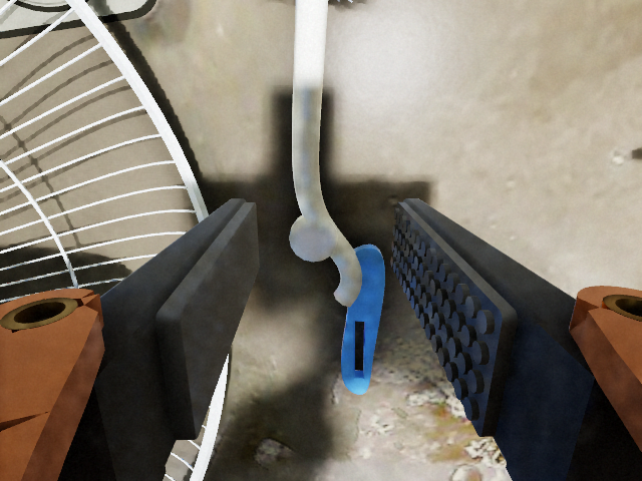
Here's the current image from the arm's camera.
the surface at (455, 76)–the white electric fan at (108, 46) distance: 13.3 centimetres
the white electric fan at (108, 46) range from camera: 13.2 centimetres
the surface at (375, 80) depth value: 15.7 centimetres
the surface at (455, 76) depth from viewpoint: 15.5 centimetres
the surface at (537, 208) distance from the surface at (469, 79): 6.8 centimetres
depth order the surface at (364, 375) vs the surface at (303, 81) - farther: the surface at (364, 375)
depth reading for the surface at (537, 208): 17.3 centimetres
